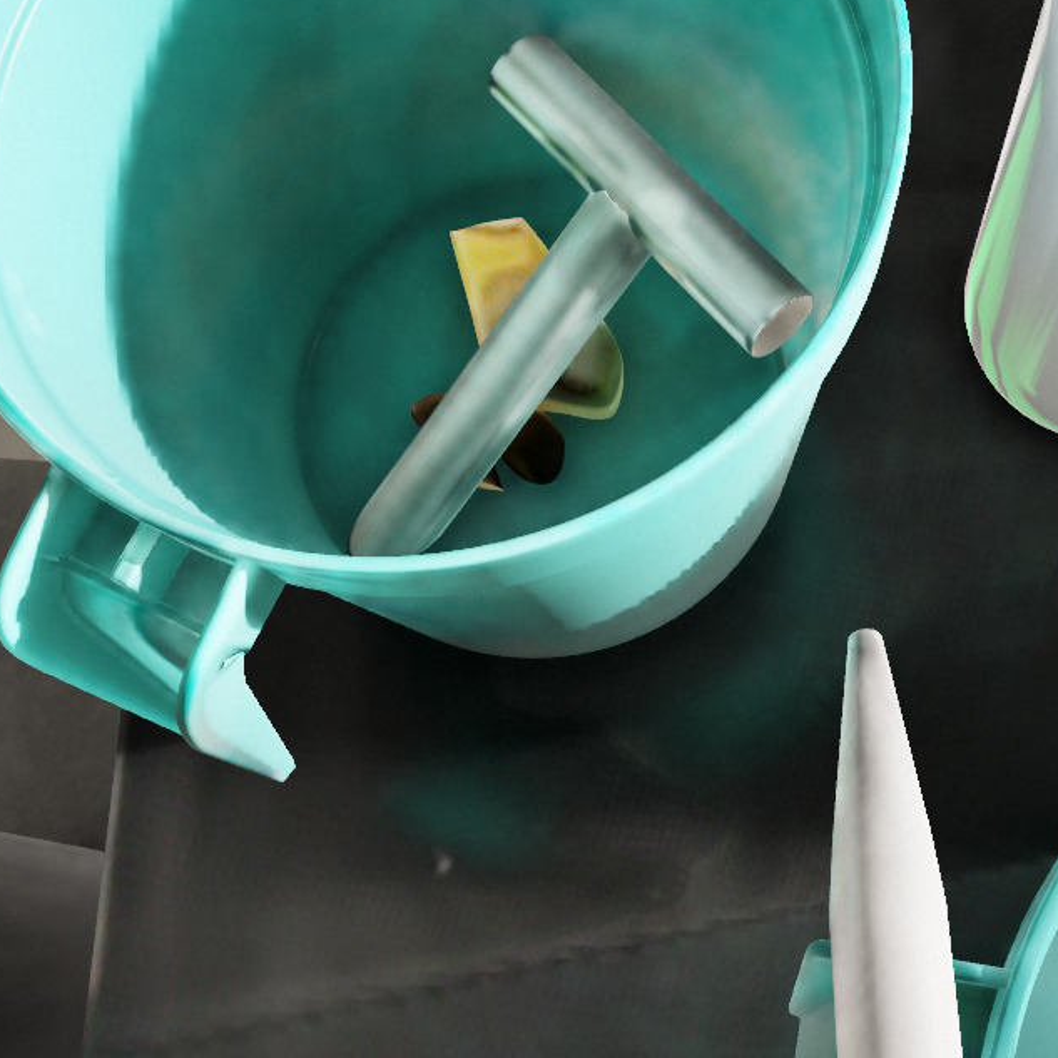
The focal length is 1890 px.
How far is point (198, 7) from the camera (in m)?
0.356
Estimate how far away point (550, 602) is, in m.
0.333
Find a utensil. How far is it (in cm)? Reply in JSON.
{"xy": [893, 846], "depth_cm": 19.7}
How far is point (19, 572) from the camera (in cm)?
27.2
